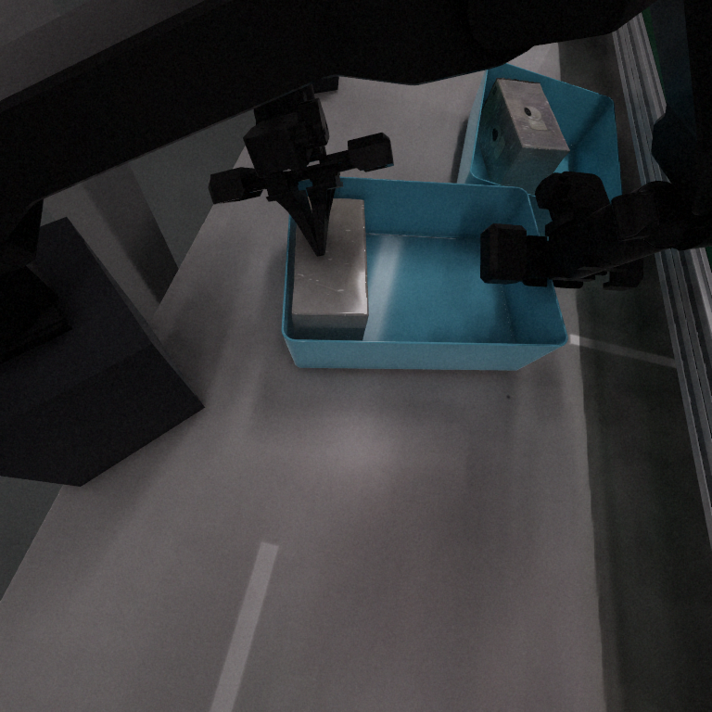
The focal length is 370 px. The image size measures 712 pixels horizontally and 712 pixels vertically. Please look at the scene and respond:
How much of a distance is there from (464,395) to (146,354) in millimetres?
373

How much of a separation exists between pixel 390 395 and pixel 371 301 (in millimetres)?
135

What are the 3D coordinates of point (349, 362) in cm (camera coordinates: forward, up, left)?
(44.4, -0.7, 0.7)

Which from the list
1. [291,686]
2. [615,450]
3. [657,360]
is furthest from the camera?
[657,360]

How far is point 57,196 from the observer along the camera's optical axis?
0.529 meters

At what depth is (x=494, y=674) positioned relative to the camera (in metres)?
0.369

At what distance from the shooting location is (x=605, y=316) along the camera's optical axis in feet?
1.895

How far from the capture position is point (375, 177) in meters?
0.622

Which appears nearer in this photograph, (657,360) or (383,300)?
(383,300)

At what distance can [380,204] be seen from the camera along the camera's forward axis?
1.683 ft

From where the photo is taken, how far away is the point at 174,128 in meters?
0.144

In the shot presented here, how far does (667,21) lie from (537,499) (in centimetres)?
43.7

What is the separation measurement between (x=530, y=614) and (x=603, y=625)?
0.085 metres

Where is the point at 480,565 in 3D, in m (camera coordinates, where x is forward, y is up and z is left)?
(0.407, -0.233, -0.138)

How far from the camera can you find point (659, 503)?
468 millimetres

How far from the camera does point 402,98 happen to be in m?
0.720

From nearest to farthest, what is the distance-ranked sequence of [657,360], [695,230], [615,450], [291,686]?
1. [695,230]
2. [291,686]
3. [615,450]
4. [657,360]

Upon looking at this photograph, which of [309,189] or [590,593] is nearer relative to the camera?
[309,189]

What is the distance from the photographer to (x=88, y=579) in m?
0.349

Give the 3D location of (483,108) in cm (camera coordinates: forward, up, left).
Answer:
(67.1, 45.2, -23.3)

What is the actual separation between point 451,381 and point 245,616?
35.0cm

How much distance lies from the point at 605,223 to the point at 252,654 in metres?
0.509

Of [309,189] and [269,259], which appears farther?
[269,259]
